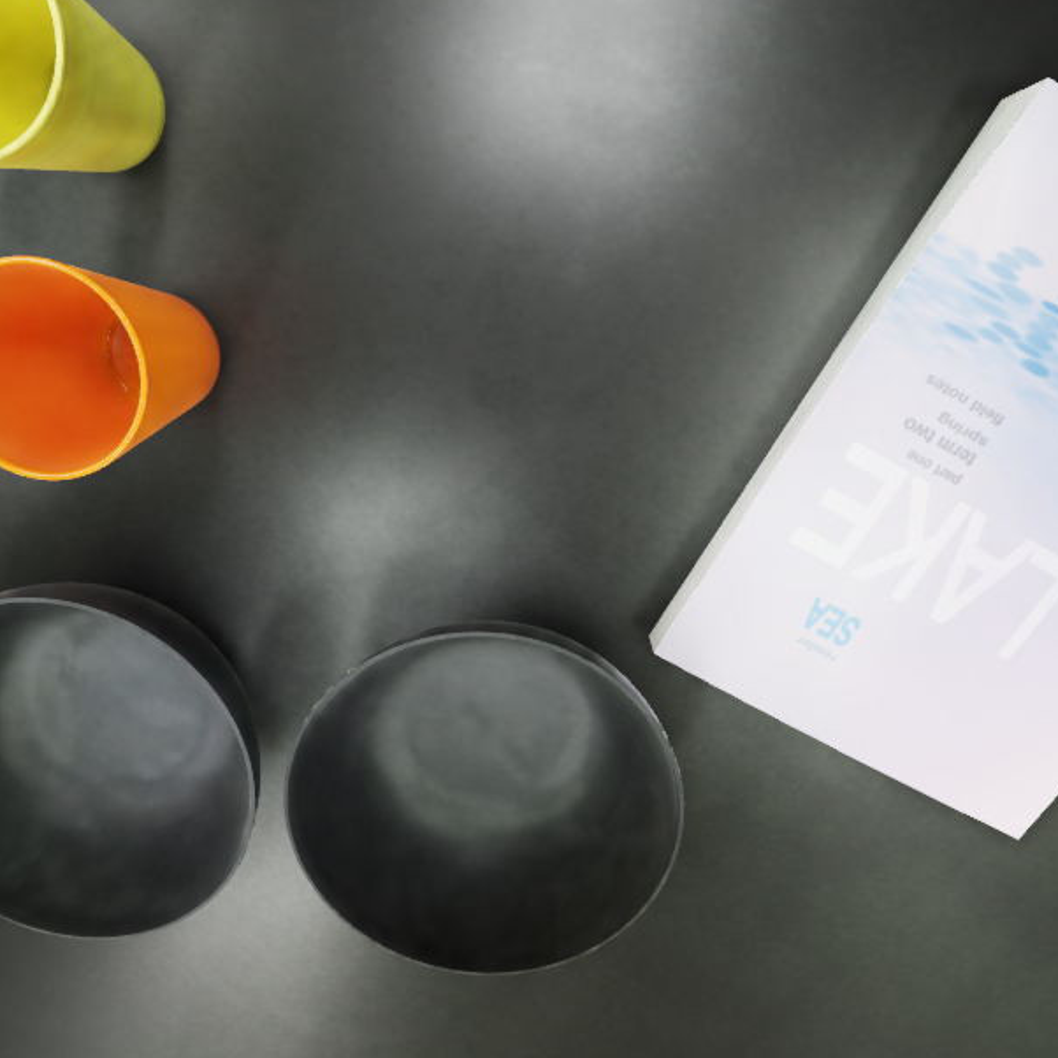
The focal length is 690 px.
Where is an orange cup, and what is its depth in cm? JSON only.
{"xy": [74, 410], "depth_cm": 29.0}
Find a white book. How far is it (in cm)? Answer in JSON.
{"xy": [985, 659], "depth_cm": 31.5}
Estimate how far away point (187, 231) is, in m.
0.309
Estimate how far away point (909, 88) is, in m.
0.283
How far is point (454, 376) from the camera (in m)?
0.317
